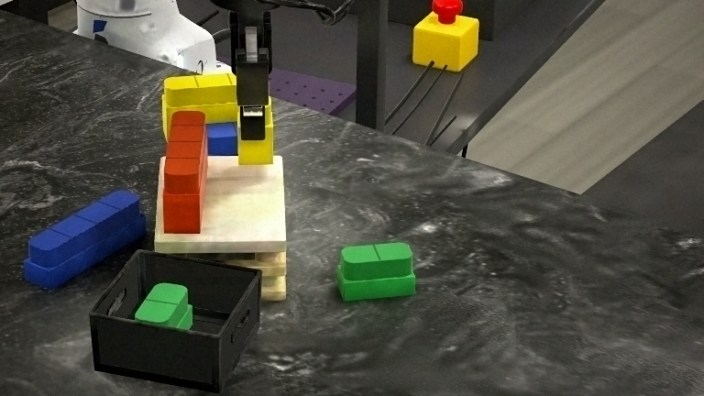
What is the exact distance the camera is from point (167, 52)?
2107 mm

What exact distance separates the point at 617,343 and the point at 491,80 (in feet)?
3.131

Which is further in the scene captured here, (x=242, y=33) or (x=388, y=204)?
(x=388, y=204)

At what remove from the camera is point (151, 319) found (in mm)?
1493

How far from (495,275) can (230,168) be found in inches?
10.14

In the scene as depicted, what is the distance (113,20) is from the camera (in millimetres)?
2073

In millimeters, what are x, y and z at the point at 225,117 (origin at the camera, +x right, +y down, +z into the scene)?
(-121, -76, 1777)

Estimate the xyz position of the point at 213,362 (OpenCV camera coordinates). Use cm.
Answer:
(-10.8, 12.8, 145.9)

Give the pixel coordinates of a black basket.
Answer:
(225,330)

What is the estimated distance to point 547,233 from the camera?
5.618ft

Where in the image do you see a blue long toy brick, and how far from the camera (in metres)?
(80,236), 1.622 metres

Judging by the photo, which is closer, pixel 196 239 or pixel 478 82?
pixel 196 239

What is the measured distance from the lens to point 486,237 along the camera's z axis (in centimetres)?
170.3

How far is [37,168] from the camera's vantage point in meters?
1.809

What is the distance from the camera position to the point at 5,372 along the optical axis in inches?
58.79

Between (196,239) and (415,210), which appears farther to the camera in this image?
(415,210)

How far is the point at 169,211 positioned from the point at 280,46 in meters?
1.008

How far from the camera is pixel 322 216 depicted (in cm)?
173.3

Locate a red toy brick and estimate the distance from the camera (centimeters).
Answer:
(192, 168), 156.3 centimeters

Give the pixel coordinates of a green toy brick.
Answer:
(391,270)

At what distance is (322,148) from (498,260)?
27.0cm
